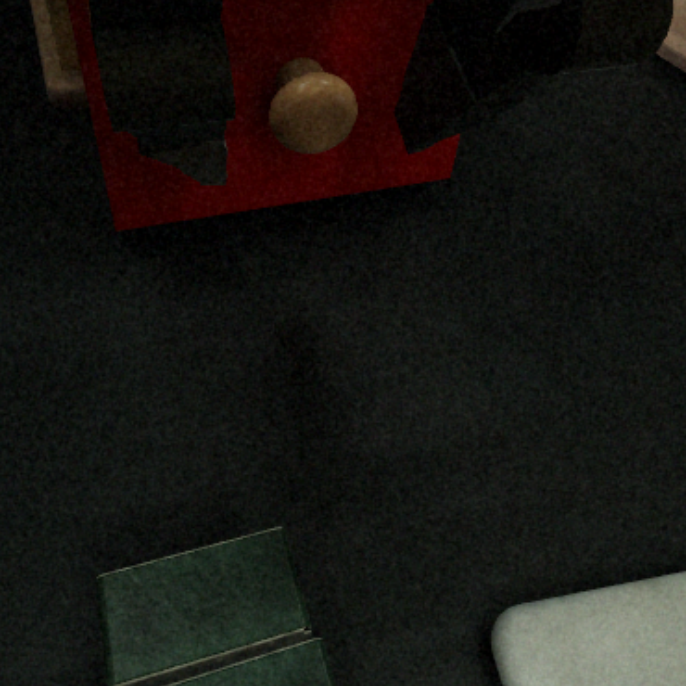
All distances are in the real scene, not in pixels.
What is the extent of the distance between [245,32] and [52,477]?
0.405ft

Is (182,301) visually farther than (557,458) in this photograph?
Yes

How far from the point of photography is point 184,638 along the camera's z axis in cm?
14.5

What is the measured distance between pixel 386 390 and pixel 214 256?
7.2 centimetres

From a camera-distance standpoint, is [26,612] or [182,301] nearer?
[26,612]

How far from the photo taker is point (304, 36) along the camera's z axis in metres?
0.209

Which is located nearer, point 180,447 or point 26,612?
point 26,612

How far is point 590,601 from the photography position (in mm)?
184

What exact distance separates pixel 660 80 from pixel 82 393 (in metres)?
0.267

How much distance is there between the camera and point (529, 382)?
0.231 meters

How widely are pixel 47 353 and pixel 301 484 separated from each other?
0.082m

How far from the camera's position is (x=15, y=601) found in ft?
0.608

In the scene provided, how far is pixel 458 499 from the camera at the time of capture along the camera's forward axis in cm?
20.7

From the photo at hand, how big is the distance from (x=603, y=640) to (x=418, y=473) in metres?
0.058

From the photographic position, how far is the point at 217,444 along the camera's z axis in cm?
21.3

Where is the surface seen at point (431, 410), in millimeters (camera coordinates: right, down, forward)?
(25, 19, 223)

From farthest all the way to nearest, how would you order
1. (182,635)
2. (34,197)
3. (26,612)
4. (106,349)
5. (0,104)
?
(0,104) → (34,197) → (106,349) → (26,612) → (182,635)

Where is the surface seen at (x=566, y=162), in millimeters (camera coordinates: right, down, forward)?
(84, -68, 295)

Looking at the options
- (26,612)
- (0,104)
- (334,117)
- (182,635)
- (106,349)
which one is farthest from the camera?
(0,104)

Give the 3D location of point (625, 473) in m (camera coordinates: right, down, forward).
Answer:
(0.076, 0.035, 0.215)

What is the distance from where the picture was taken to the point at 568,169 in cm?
29.2

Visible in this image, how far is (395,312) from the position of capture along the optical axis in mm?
244
